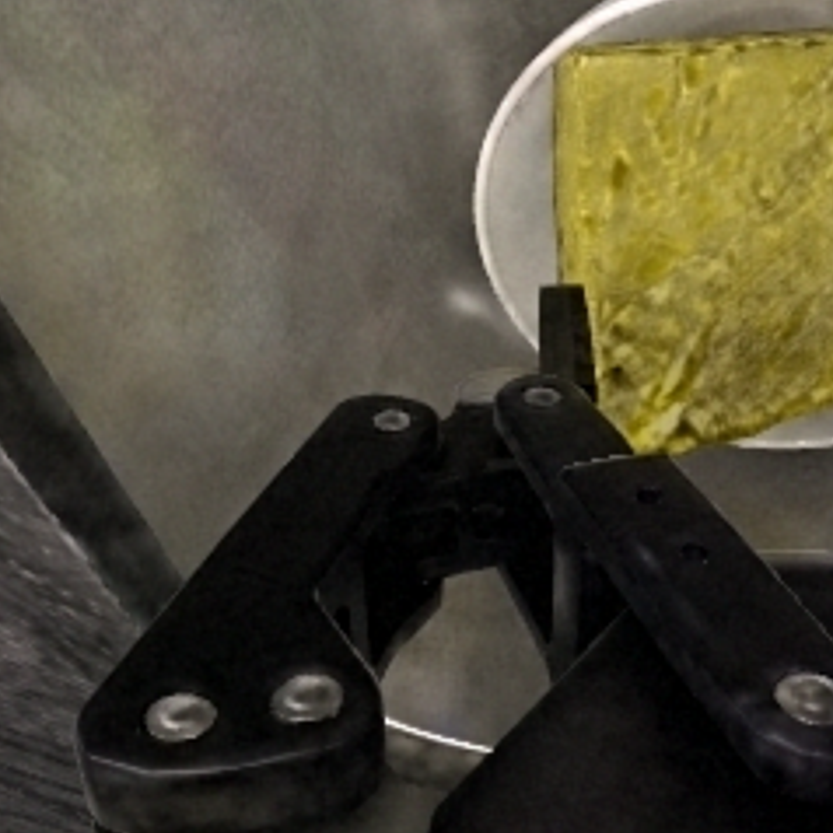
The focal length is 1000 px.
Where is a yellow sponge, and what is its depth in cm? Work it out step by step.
Location: (789, 159)
Edges: (731, 35), (731, 441)
Apparent size = 441 - 35 = 406 px
Actual size ~ 8.5 cm
Depth = focal length * actual size / apparent size = 1000 * 8.5 / 406 = 20.9 cm
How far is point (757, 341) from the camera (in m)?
0.214
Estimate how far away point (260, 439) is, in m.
0.222
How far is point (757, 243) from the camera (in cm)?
20.6
